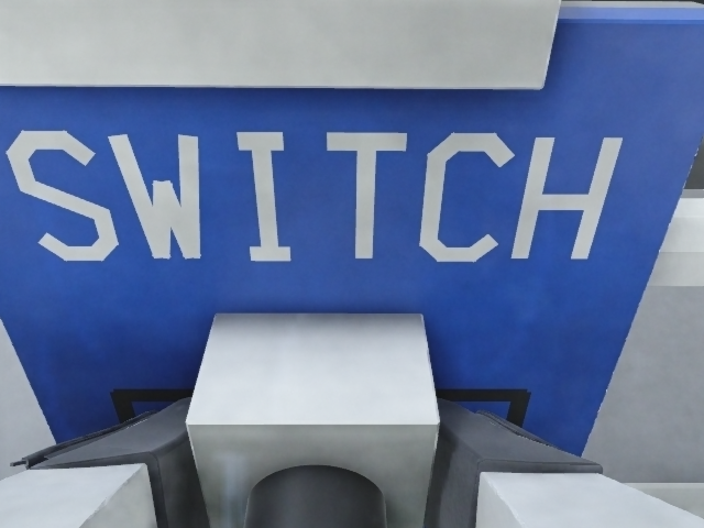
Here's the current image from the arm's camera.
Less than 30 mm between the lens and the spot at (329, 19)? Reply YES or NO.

NO

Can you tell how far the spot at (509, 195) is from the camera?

The spot at (509, 195) sits about 64 mm away.

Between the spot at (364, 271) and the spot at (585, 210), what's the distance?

It's about 26 mm.

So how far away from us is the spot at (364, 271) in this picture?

Looks like 70 mm.

